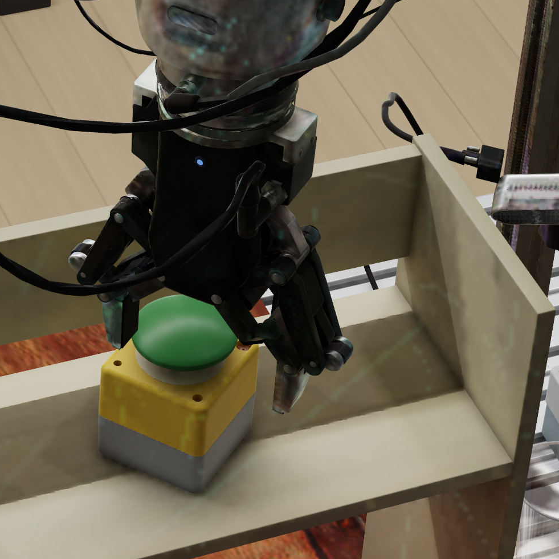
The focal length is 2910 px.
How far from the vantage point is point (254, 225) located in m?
1.431

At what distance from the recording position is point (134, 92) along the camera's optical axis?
146.2cm

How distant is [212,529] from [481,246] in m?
0.225

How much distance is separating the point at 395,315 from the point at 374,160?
0.383ft

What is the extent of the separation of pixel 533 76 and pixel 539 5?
0.188 feet

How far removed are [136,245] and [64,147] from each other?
183.6 centimetres

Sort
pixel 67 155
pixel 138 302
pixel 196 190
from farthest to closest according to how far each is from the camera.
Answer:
pixel 67 155 > pixel 138 302 > pixel 196 190

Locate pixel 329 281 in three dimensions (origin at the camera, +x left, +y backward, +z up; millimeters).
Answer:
(-38, -2220, -2)

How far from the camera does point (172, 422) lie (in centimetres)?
163.7

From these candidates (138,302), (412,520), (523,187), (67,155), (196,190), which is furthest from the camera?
(67,155)

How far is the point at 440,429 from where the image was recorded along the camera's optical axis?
172.0 cm

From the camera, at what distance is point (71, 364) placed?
174.0 centimetres

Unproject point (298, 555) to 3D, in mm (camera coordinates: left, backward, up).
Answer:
(-13, -2002, -190)

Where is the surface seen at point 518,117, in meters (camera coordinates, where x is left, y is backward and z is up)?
(-0.149, -1.810, 0.101)

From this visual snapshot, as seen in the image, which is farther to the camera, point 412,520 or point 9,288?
point 412,520

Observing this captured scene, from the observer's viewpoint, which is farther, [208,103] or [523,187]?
[523,187]

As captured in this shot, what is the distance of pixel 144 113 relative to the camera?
1466 millimetres

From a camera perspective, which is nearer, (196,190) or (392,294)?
(196,190)

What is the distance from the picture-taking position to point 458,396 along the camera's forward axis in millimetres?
1743

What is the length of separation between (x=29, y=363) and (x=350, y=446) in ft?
1.573

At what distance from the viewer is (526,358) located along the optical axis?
5.426ft

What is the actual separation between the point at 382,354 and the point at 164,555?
215 mm

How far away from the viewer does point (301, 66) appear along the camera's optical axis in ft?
4.441
